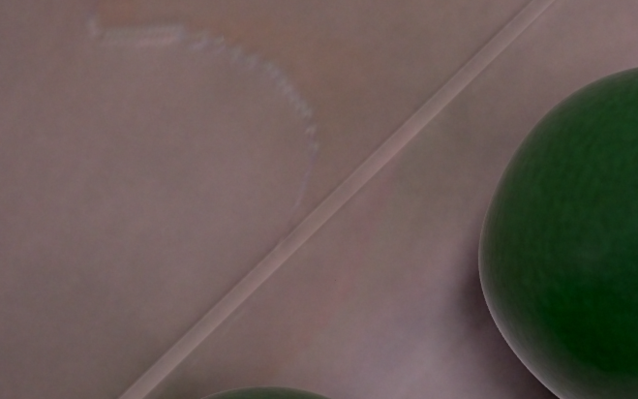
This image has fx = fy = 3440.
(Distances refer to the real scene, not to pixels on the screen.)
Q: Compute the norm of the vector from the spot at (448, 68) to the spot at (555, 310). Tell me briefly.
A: ~4.2 cm
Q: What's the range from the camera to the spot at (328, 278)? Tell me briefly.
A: Somewhere near 50.6 cm.
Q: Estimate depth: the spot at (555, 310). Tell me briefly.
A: 48.8 cm, roughly.
